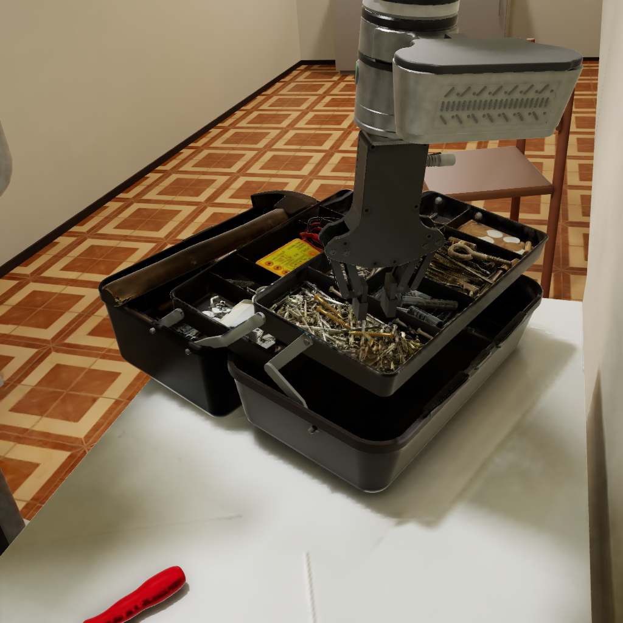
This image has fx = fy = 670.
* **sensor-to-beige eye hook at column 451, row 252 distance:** 65.1 cm.
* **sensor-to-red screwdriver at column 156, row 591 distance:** 50.0 cm.
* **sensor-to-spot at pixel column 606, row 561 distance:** 65.7 cm.
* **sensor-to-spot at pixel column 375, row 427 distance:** 65.0 cm.
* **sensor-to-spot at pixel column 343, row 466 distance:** 57.9 cm.
